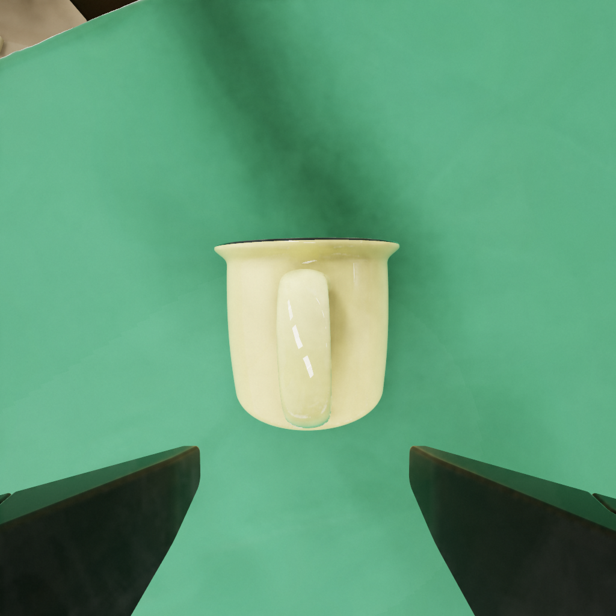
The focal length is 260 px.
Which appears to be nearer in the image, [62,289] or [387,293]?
[387,293]

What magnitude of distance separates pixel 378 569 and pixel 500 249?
0.268m

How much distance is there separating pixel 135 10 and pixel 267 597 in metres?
0.448

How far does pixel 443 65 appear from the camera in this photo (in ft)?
0.591

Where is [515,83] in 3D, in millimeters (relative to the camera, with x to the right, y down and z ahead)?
(140, -152, 179)

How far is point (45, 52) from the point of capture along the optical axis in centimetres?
18.5

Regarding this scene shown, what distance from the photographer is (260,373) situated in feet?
0.385

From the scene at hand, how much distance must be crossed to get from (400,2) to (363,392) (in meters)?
0.252

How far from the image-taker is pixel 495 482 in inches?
1.63

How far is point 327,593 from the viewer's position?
0.218 m

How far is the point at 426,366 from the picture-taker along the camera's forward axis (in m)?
0.199

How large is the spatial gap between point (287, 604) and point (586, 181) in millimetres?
396

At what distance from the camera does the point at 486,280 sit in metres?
0.193

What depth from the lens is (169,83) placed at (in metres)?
0.184

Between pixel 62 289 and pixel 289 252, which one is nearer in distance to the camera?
pixel 289 252

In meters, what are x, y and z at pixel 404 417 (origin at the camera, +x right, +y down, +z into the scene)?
(0.074, 0.084, 0.203)

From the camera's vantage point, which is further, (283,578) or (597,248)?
(283,578)
